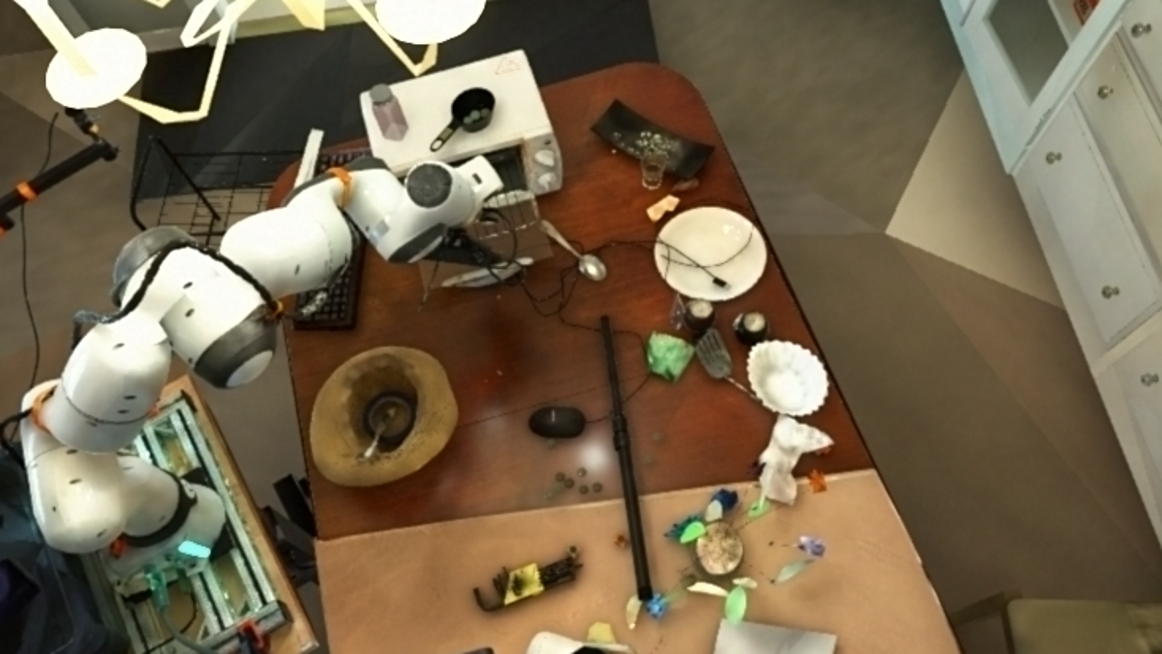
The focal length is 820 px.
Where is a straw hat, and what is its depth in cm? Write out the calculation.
Location: (436, 395)
Edges: (310, 439), (452, 391)
Size in the image = √((452 - 310)² + (439 - 391)²) = 150 px
True size ≈ 27.6 cm
Distance from the camera = focal length · true size / size in the image = 820 · 27.6 / 150 = 150.9 cm
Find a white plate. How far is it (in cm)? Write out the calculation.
Location: (697, 235)
Edges: (655, 254), (765, 254)
Size in the image = 765 - 655 = 110 px
True size ≈ 21.9 cm
Distance from the camera = focal length · true size / size in the image = 820 · 21.9 / 110 = 163.3 cm
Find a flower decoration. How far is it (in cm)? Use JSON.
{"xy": [722, 561], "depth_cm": 138.8}
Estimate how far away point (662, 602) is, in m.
1.382
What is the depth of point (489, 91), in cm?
159.4
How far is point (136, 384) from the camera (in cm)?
95.9
